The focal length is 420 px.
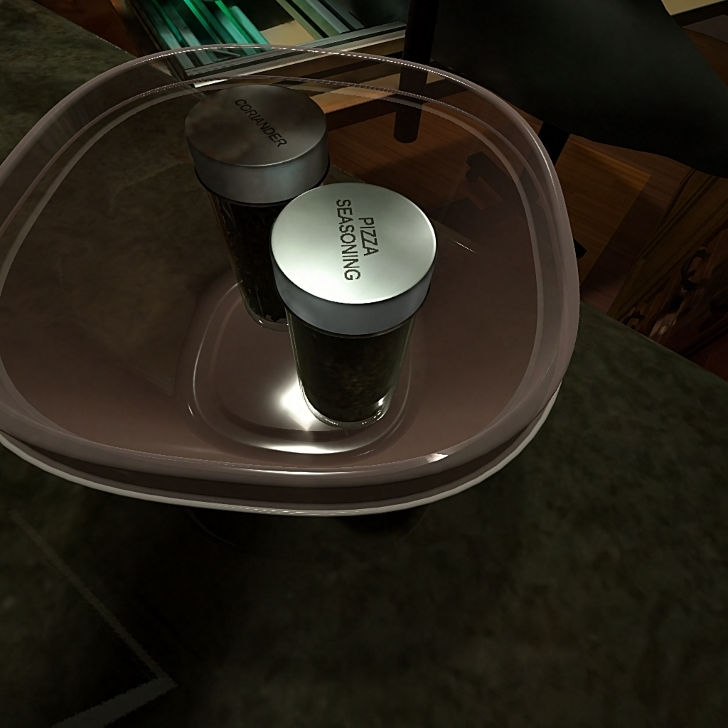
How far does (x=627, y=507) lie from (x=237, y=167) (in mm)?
190

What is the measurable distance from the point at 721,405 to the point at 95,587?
27.2 cm

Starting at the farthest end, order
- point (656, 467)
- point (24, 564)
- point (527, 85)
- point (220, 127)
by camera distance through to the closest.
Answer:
point (527, 85), point (656, 467), point (24, 564), point (220, 127)

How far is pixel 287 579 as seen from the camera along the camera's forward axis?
0.497 feet

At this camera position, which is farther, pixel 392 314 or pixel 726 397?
pixel 726 397

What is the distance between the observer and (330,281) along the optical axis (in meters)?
0.101

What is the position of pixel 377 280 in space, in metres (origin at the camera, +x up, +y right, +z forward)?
(0.020, 0.003, 0.102)

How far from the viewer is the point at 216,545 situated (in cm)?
15.6

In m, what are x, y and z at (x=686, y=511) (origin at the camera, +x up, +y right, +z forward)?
(-0.060, 0.132, 0.171)

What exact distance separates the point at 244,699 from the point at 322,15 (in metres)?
0.707

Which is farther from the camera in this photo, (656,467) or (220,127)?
(656,467)

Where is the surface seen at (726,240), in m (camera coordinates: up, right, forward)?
(0.179, 0.526, 0.608)

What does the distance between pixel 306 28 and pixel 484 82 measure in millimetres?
278

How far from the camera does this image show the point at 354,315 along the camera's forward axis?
0.332 ft

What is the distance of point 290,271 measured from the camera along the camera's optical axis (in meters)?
0.102

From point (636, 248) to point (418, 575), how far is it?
1781 mm

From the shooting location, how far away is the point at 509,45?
48.4cm

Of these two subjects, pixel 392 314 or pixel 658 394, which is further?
pixel 658 394

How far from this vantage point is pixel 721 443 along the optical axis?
18.6 centimetres

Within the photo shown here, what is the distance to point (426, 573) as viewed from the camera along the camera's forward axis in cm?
15.5

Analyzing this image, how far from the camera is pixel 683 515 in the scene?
0.558ft

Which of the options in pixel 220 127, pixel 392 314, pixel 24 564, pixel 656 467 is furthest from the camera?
pixel 656 467
